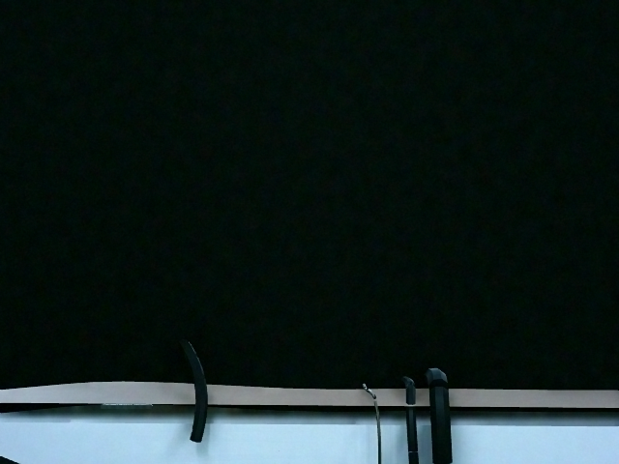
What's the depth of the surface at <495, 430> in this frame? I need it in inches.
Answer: 28.2
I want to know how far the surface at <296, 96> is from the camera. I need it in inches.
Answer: 28.0
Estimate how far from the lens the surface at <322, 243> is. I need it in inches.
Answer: 28.4
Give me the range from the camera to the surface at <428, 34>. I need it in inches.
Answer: 28.1
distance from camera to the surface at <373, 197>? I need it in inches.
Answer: 28.4
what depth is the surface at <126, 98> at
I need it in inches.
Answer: 27.8
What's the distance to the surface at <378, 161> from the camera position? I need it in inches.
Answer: 28.3
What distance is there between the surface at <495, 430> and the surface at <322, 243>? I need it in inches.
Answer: 5.0
